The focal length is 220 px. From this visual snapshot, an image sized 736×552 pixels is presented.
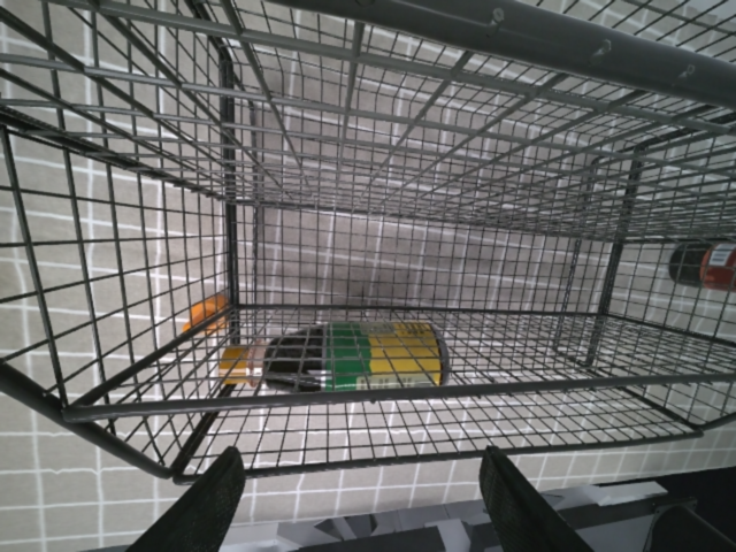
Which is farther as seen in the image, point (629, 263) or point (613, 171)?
point (629, 263)

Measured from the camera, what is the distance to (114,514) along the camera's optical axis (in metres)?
0.226

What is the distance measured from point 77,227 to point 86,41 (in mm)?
220

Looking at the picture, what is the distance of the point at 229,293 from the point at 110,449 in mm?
101

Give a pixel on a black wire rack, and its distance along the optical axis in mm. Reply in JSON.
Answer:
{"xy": [516, 22], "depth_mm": 21}

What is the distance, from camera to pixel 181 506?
0.070m

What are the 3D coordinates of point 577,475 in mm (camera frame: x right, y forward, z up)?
(309, 329, -294)

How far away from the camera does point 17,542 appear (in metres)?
0.215

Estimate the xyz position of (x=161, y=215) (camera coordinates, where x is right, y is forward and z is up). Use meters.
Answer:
(-0.174, 0.188, 0.051)

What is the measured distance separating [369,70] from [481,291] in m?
0.239

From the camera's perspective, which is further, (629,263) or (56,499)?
(629,263)

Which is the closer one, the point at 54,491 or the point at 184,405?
the point at 184,405

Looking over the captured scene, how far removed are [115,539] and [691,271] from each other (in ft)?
2.311

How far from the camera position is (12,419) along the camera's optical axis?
19.6 centimetres

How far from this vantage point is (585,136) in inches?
9.42

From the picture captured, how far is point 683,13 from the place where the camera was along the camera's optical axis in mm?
232

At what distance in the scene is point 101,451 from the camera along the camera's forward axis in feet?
0.700

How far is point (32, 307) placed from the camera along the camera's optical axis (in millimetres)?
185
